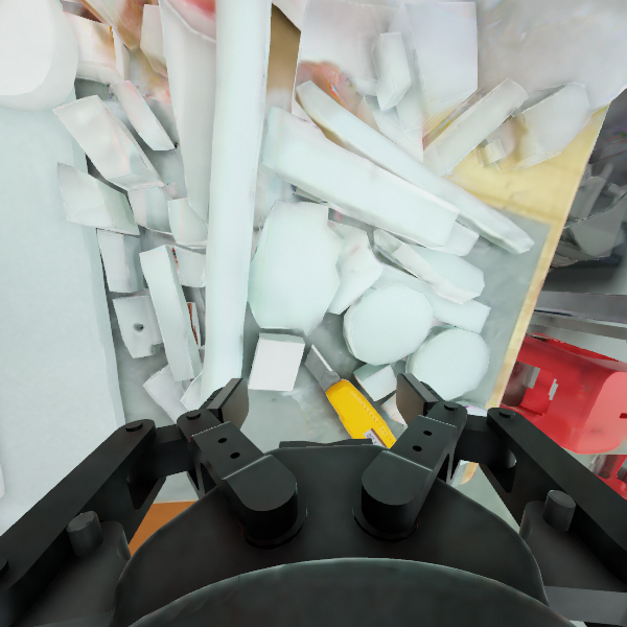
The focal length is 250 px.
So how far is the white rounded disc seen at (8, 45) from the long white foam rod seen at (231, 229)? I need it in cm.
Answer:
about 14.3 centimeters
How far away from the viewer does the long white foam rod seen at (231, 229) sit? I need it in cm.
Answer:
about 16.0 centimeters
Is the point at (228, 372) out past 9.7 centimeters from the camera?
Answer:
yes
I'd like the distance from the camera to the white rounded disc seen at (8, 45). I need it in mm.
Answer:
about 167 millimeters
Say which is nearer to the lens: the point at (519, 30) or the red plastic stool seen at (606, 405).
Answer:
the point at (519, 30)
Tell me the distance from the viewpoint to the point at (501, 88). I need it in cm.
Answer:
about 20.4 centimeters
